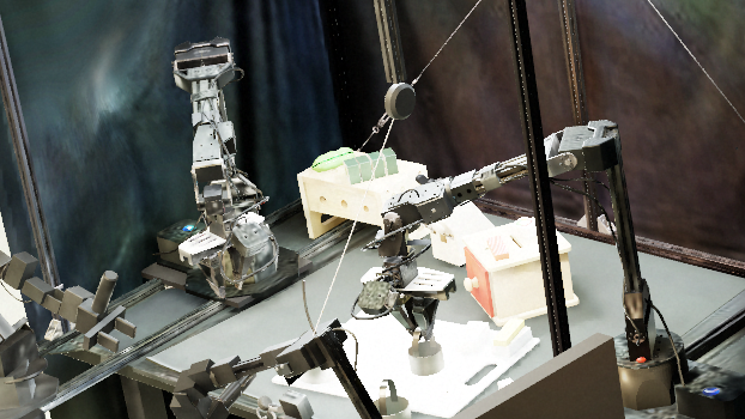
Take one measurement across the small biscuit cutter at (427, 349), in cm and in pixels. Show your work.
Physical size ≈ 5.5 cm
Endpoints: (407, 354), (441, 347)
Size in the image = √((441 − 407)² + (354 − 347)²) = 35 px
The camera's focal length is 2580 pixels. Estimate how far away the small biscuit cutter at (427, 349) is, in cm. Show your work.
Distance from the camera = focal length × physical size ÷ size in the image = 2580 × 5.5 ÷ 35 = 405.4 cm
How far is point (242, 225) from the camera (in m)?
4.157
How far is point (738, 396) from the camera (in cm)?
385.3
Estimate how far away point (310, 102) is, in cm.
488.4
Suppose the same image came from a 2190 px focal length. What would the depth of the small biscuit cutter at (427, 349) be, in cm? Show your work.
Distance from the camera = focal length × physical size ÷ size in the image = 2190 × 5.5 ÷ 35 = 344.1 cm
